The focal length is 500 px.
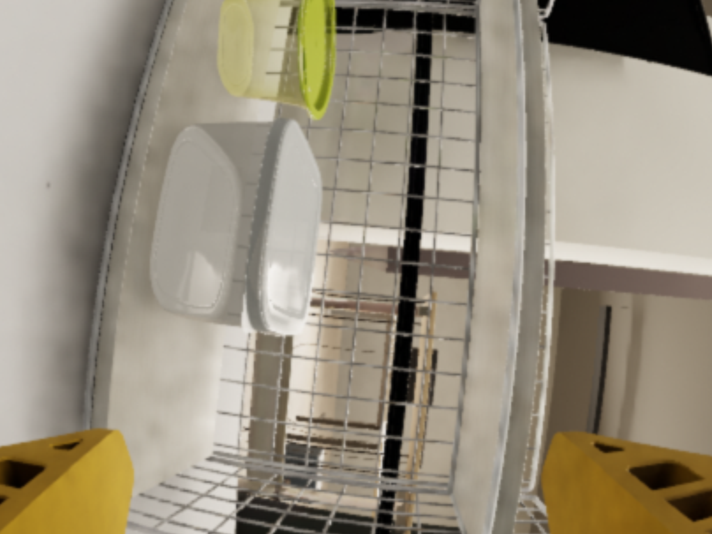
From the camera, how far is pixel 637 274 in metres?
1.360

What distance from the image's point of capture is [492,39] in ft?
1.034

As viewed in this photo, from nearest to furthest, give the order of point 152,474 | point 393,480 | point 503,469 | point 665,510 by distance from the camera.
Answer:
point 665,510 → point 503,469 → point 152,474 → point 393,480

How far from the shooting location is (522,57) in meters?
0.215

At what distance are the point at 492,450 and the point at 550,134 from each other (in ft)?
0.848

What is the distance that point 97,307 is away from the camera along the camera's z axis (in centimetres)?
21.1

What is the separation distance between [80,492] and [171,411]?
21.8 cm

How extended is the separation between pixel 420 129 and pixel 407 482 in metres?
0.931

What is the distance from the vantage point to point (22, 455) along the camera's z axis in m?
0.068

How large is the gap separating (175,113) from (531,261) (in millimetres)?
192

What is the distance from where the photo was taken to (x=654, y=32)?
3.811ft

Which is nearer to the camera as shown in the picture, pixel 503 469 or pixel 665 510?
pixel 665 510

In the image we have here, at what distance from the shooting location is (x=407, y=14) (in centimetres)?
122.5

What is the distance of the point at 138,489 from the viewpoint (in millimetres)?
230

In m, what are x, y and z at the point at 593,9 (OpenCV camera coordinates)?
(0.679, -0.736, 1.191)

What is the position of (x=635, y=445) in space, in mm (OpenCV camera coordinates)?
(52, 33, 78)

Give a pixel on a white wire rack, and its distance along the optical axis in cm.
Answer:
(154,360), 24.8 cm

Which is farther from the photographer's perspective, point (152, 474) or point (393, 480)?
point (393, 480)

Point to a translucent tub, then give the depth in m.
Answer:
(249, 18), 0.274 m

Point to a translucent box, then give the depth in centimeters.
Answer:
[212,261], 22.5 centimeters
